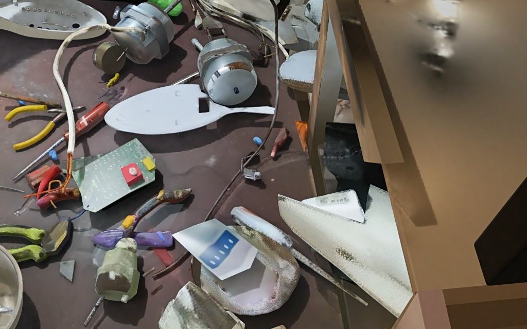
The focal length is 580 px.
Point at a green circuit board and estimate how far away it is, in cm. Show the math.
Position in the image: (108, 189)
Edges: (95, 160), (118, 203)
Size in pixels = √((118 - 95)² + (203 - 160)²) = 49 px
Physical size ≈ 7.3 cm
Distance = focal length · physical size / size in pixels = 580 · 7.3 / 49 = 86.4 cm
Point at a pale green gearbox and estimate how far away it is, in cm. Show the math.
Position in the image: (124, 280)
Edges: (96, 279), (137, 290)
Size in pixels = √((137 - 96)² + (290 - 279)²) = 42 px
Physical size ≈ 5.4 cm
Distance = focal length · physical size / size in pixels = 580 · 5.4 / 42 = 74.6 cm
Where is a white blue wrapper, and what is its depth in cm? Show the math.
Position in the image: (231, 257)
Edges: (195, 225), (283, 304)
Size in pixels = √((283 - 195)² + (304 - 225)²) = 118 px
Physical size ≈ 15.6 cm
Distance = focal length · physical size / size in pixels = 580 · 15.6 / 118 = 76.7 cm
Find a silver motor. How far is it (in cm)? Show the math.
Position in the image: (224, 75)
Edges: (211, 98), (232, 40)
Size in pixels = √((232 - 211)² + (98 - 40)²) = 62 px
Physical size ≈ 10.0 cm
Distance = focal length · physical size / size in pixels = 580 · 10.0 / 62 = 93.5 cm
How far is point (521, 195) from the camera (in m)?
0.313
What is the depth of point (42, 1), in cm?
103.2
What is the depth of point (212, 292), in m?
0.742
